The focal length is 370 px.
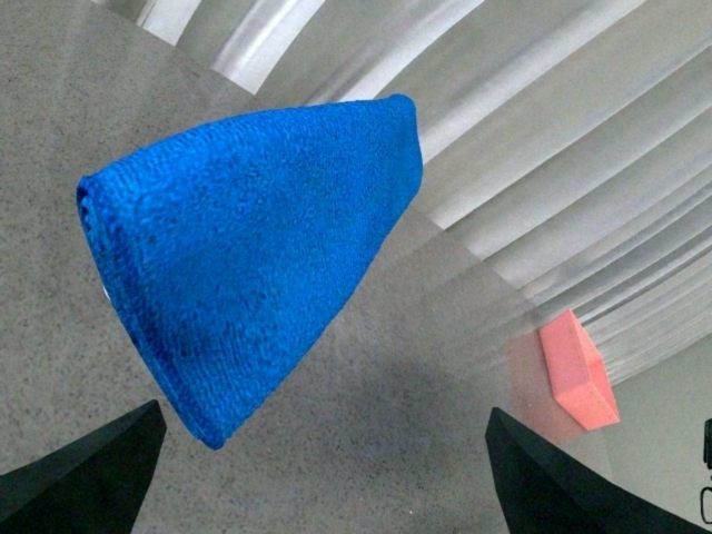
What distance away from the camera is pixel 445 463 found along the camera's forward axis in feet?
1.19

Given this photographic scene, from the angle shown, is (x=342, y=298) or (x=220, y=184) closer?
(x=220, y=184)

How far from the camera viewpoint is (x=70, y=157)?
0.22 meters

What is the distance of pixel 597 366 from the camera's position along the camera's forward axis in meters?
0.95

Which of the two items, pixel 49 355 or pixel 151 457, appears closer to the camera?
pixel 151 457

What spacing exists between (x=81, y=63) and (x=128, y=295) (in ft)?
1.15

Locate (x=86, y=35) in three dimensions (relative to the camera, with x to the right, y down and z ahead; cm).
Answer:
(-30.8, -26.5, 28.2)

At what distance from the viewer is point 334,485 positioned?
10.06 inches

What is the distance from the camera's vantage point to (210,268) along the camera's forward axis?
0.375 ft

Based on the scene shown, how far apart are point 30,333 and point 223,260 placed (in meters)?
0.16

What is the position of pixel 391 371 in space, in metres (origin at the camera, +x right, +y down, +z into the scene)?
(0.037, 0.110, 0.379)

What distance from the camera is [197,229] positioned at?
0.10m

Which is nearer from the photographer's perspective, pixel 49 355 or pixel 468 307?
pixel 49 355

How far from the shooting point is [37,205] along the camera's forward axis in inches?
7.43

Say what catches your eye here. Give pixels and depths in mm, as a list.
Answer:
- blue towel (264, 200): 128 mm
- pink bin (571, 387): 708 mm

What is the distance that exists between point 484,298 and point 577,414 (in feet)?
1.48

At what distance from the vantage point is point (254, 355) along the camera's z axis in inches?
5.32

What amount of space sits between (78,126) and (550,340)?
0.99 m
